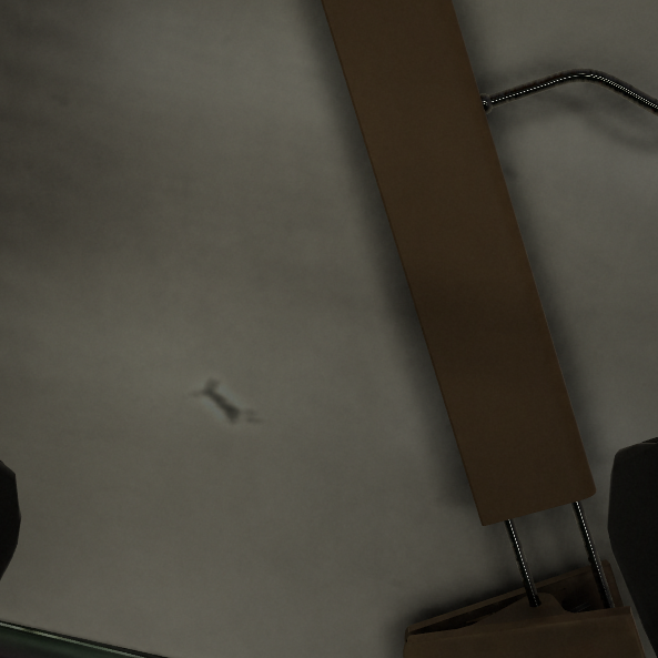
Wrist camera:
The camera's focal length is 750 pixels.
[request] Tell me how far into the scene the empty wooden hanger seen at [403, 79] sits, measured from the camera. Report lengths in cm. Answer in a sentence.
[reply] That's 17 cm.
[request] Estimate the distance from the camera to the spot at pixel [37, 152]. Report lengths in cm. Tell me briefly.
[reply] Approximately 19 cm.
[request] Is the spot at pixel [472, 119] located more distant from the camera compared to the spot at pixel [229, 363]?
[reply] no
[request] How far from the camera would you say the spot at pixel [355, 535] is in cm? Answer in a sentence.
[reply] The depth is 20 cm.
[request] What's the camera depth reading for the spot at pixel [337, 443] in cm? Tell me briefly.
[reply] Roughly 20 cm from the viewpoint.
[request] Estimate depth: the spot at pixel [300, 486]. Report lengths in cm. Tell me briefly.
[reply] 20 cm or so.
[request] How far from the camera would you say the spot at pixel [172, 451] is in cm? Tell me briefly.
[reply] Around 20 cm.
